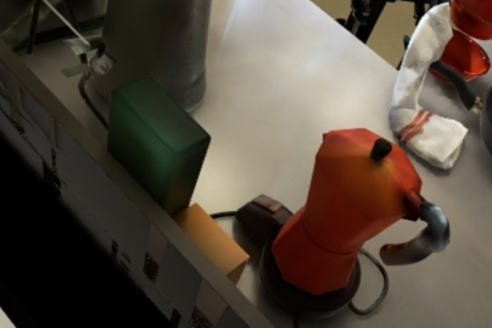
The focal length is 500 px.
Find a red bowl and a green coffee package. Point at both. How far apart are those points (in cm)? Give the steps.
Red bowl: pixel (479, 14), depth ≈ 110.9 cm
Green coffee package: pixel (162, 134), depth ≈ 46.7 cm
Gap in the image plane ≈ 60.2 cm
Depth gap = 110.9 − 46.7 = 64.2 cm
Straight-line distance = √(gap in the image plane² + depth gap²) = √(60.2² + 64.2²) = 88.0 cm
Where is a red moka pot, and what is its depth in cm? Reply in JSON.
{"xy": [361, 194], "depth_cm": 45.2}
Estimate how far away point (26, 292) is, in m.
1.188
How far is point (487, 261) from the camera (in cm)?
76.2
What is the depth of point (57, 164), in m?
0.593
